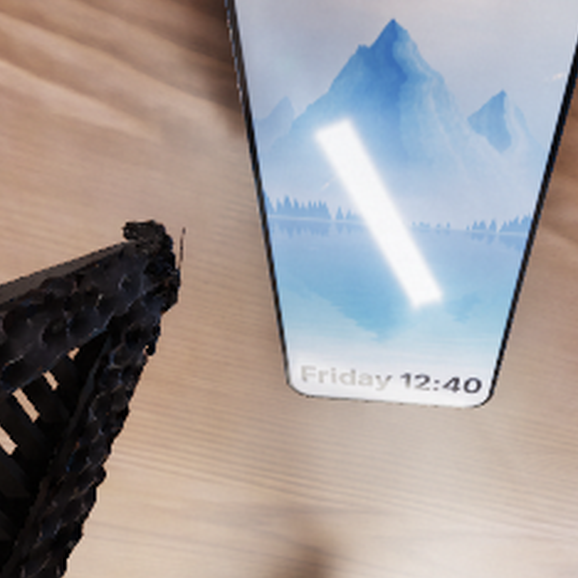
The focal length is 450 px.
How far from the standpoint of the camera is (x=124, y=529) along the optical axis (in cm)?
31.1

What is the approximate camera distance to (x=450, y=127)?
3.64 inches

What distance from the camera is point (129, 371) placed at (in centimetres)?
9.9

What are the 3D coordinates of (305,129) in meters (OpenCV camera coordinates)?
(0.006, -0.039, 0.104)

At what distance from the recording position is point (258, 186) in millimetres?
119

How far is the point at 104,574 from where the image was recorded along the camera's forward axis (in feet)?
1.198

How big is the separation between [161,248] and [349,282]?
55 millimetres

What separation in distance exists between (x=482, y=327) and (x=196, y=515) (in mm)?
209

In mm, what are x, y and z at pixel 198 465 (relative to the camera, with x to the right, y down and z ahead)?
(-32, 77, 246)

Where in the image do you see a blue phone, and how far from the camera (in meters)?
(428, 102), 0.090 meters

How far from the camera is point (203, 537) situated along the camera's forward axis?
0.998 feet

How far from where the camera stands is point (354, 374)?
0.163 metres

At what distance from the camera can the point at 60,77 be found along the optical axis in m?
0.121
